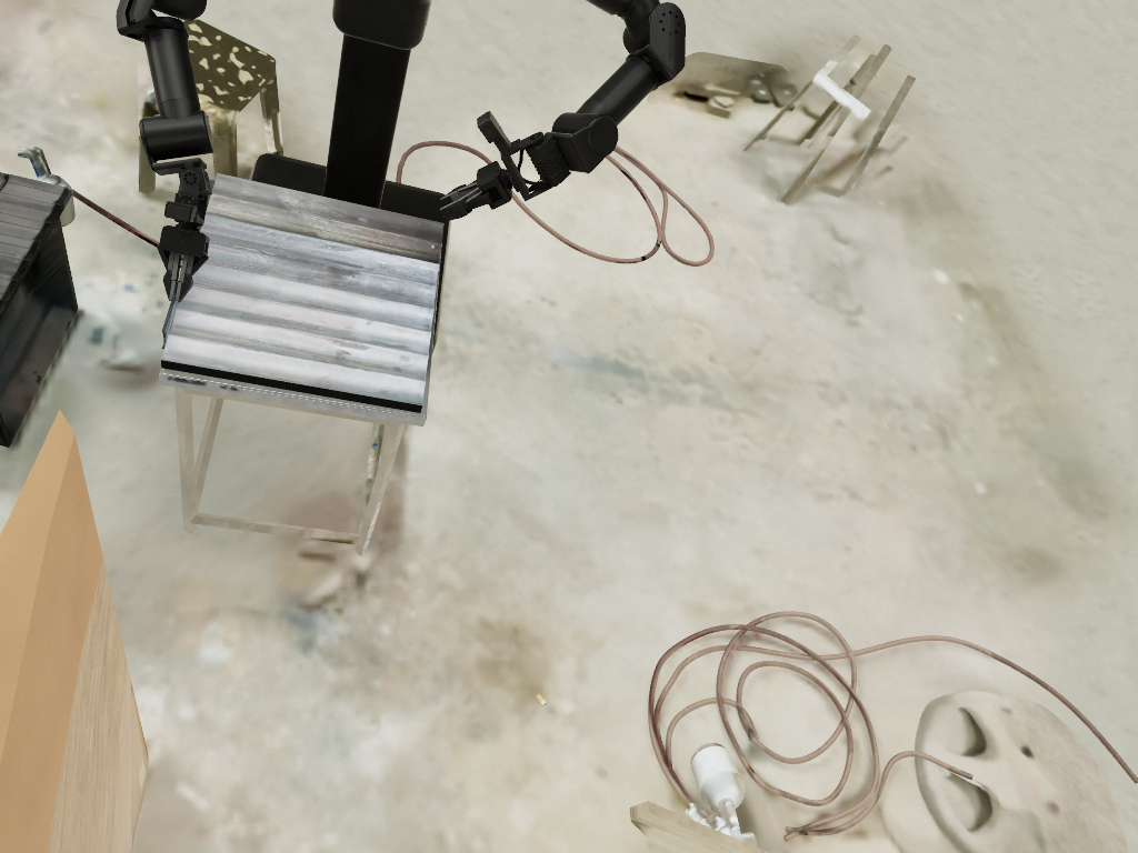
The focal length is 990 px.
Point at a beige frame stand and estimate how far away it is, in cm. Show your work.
Location: (183, 399)
Edges: (179, 459), (384, 492)
Size in pixels = sqrt((384 - 179)^2 + (492 - 459)^2) = 208 px
Actual size ≈ 44.0 cm
Distance from the camera = focal length * actual size / size in pixels = 990 * 44.0 / 208 = 209.4 cm
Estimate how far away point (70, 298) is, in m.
2.593
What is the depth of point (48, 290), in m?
2.601
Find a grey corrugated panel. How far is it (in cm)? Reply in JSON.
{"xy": [283, 277], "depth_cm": 199.4}
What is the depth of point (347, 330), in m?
1.978
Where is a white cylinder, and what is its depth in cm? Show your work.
Location: (730, 788)
Edges: (689, 804), (745, 792)
Size in pixels = sqrt((745 - 689)^2 + (804 - 792)^2) = 57 px
Actual size ≈ 13.7 cm
Distance from the camera = focal length * actual size / size in pixels = 990 * 13.7 / 57 = 237.9 cm
